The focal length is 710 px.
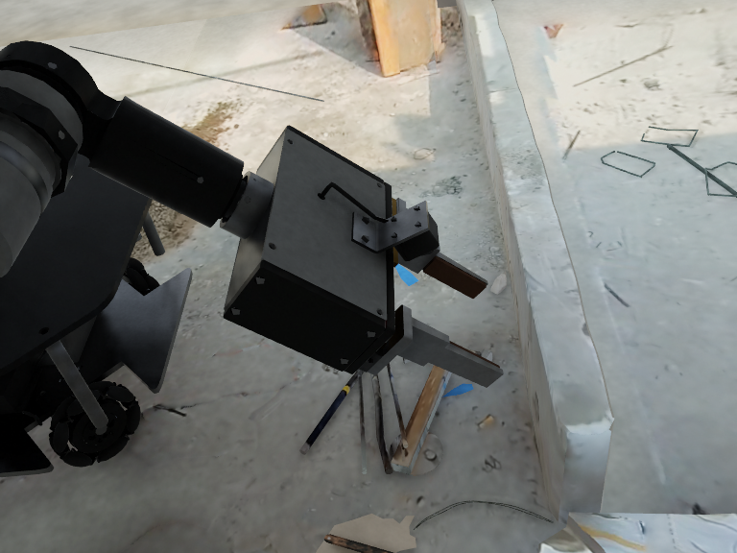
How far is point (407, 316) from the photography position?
405 mm

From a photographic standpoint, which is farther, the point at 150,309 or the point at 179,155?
the point at 150,309

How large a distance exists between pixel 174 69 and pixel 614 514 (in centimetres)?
187.8

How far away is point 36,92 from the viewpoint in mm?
335

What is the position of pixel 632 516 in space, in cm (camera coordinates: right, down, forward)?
(32.6, 29.5, 87.6)

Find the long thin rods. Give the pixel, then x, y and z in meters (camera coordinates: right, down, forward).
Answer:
(360, 395), at (-0.013, 0.186, 1.114)

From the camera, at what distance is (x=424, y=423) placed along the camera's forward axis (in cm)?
105.6

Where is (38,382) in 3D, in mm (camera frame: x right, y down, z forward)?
(-504, 162, 1086)

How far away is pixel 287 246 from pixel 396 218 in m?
0.08

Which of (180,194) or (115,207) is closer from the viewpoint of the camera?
(180,194)

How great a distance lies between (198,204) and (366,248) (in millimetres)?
99

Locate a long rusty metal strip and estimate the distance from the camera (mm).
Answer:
[363,547], 936 mm

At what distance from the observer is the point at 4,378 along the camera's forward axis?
3.427 ft

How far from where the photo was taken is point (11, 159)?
0.31 meters

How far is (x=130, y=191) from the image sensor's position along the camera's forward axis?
110.6 cm

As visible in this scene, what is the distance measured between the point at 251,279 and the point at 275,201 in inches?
2.28

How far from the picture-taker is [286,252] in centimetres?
37.2

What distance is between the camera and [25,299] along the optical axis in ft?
3.08

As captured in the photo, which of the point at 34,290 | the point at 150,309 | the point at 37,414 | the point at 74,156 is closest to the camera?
the point at 74,156
